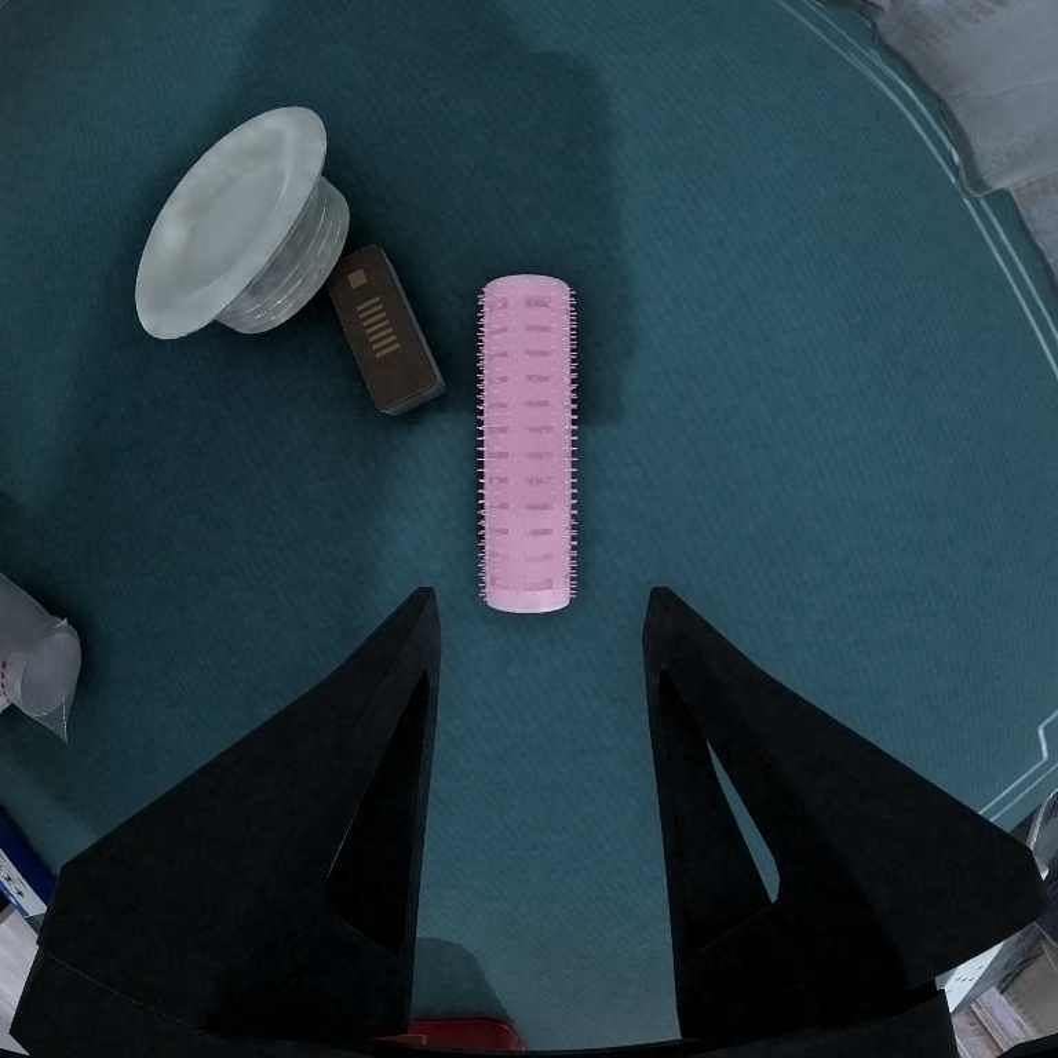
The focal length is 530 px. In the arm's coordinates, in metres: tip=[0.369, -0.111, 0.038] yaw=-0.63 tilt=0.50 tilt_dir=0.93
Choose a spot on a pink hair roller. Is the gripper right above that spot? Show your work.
Pink hair roller: at (524, 301)
Where the gripper would land: (539, 587)
Gap right in the picture ≈ -0.004 m
Gap up in the picture ≈ 0.064 m
Picture right, in the arm's axes = (cos(yaw), sin(yaw)) = (cos(-0.63), sin(-0.63)) = (0.808, -0.589)
Picture up, in the arm's axes = (-sin(yaw), cos(yaw)) = (0.589, 0.808)
Move = gap right · picture right + gap up · picture up = -0.004 · (0.808, -0.589) + 0.064 · (0.589, 0.808) = (0.034, 0.054) m
Target = tip + move = (0.369, -0.111) + (0.034, 0.054) = (0.403, -0.057) m
Distance to move = √(0.034² + 0.054²) = 0.064 m
Lined up (within 0.02 m)? 0.064 ≥ 0.02, so no
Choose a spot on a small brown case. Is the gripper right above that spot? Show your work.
Small brown case: at (391, 325)
Where the gripper would land: (539, 587)
Gap right in the picture ≈ -0.034 m
Gap up in the picture ≈ 0.060 m
Picture right, in the arm's axes = (cos(yaw), sin(yaw)) = (cos(-0.63), sin(-0.63)) = (0.808, -0.589)
Picture up, in the arm's axes = (-sin(yaw), cos(yaw)) = (0.589, 0.808)
Move = gap right · picture right + gap up · picture up = -0.034 · (0.808, -0.589) + 0.060 · (0.589, 0.808) = (0.008, 0.069) m
Target = tip + move = (0.369, -0.111) + (0.008, 0.069) = (0.377, -0.042) m
Distance to move = √(0.008² + 0.069²) = 0.069 m
Lined up (within 0.02 m)? 0.069 ≥ 0.02, so no
